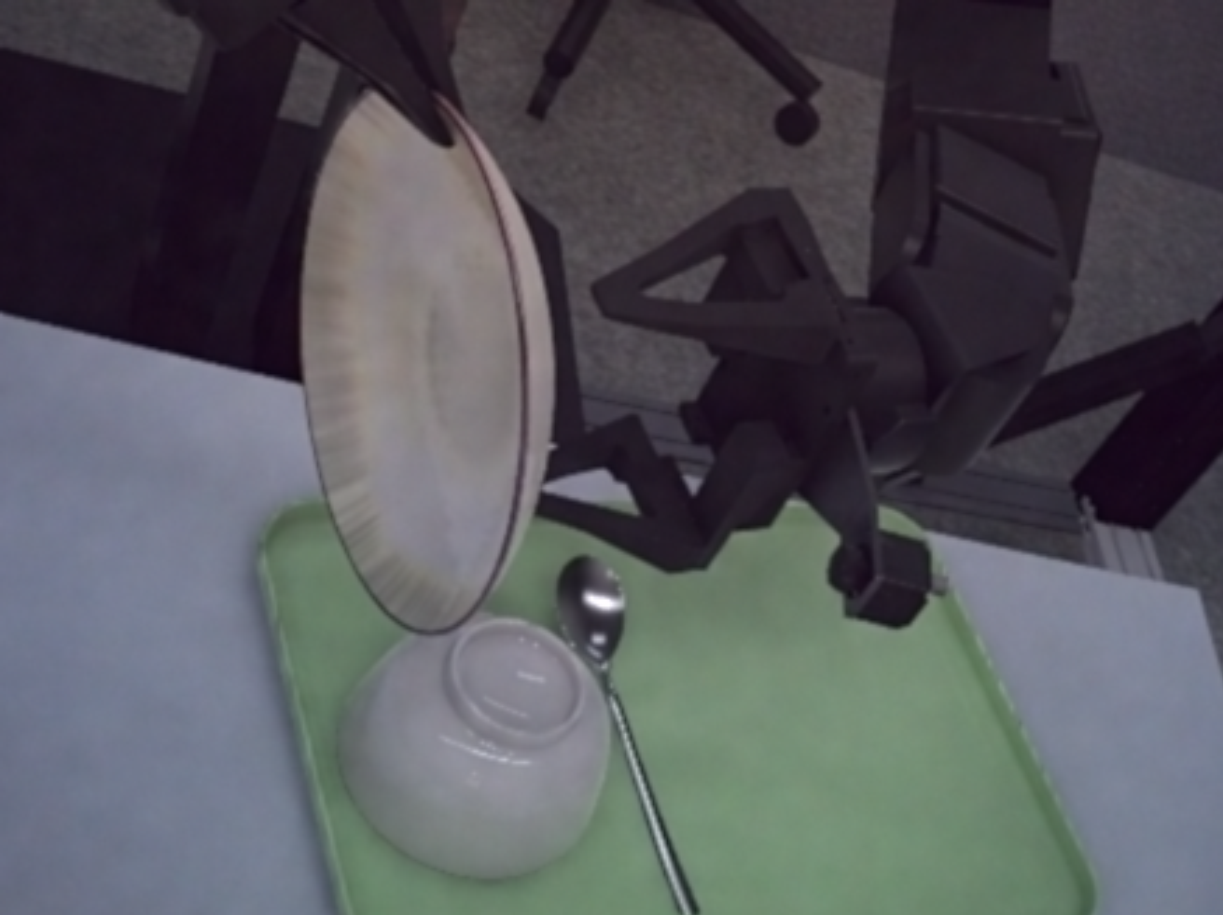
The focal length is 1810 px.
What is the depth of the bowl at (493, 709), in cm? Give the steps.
Physical size ≈ 11.2 cm
Edges: (386, 653), (574, 842)
Size in pixels = √((574 − 386)² + (842 − 653)²) = 267 px
Depth = focal length × physical size / size in pixels = 1810 × 11.2 / 267 = 75.9 cm
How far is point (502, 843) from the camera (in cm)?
73.6
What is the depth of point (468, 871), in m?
0.744
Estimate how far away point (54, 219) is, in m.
1.422
